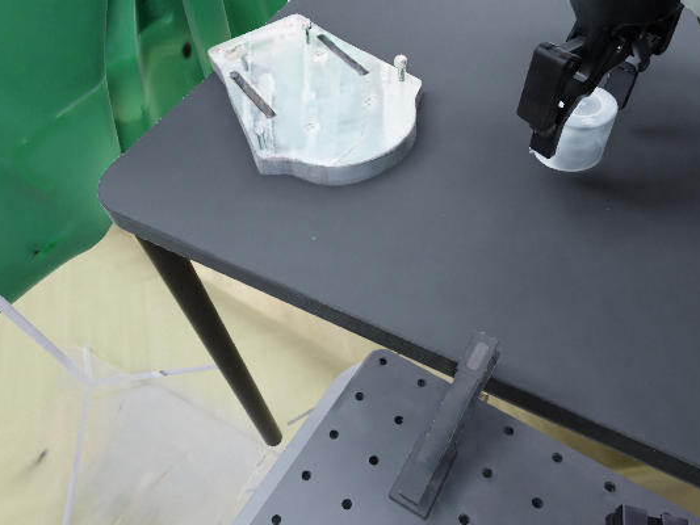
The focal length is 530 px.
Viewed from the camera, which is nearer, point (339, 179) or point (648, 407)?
point (648, 407)

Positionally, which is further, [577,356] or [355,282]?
[355,282]

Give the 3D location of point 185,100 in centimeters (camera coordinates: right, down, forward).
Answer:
(-18.7, -18.4, 60.0)

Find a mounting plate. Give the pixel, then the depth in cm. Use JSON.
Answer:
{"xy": [359, 121], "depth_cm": 51.8}

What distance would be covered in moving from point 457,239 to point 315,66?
26.7cm

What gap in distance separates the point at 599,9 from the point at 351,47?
297mm

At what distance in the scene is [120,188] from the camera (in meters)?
0.52

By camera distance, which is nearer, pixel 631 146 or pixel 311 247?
pixel 311 247

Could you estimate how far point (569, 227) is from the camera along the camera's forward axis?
1.464 feet

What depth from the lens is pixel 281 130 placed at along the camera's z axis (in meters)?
0.52

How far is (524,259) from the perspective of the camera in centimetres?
43.1

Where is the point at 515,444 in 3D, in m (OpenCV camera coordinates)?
(0.100, 0.110, 0.327)

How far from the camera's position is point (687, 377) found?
36.3 cm

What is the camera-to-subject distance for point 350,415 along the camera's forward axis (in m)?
0.35

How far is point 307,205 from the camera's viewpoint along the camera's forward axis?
19.13 inches

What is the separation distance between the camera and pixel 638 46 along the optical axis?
40.6 centimetres

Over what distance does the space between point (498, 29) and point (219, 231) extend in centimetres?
40.8

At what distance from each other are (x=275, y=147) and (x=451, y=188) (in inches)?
6.65
